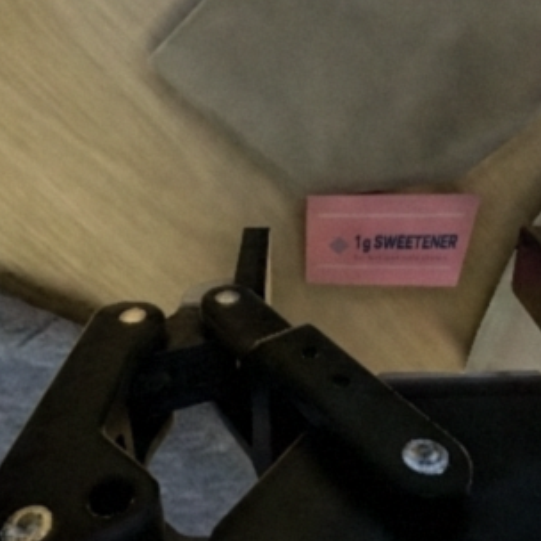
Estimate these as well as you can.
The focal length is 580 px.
The camera sees the pink packet at (424, 241) at a depth of 0.20 metres.
Taking its longest dimension, the pink packet at (424, 241) measures about 0.06 metres.
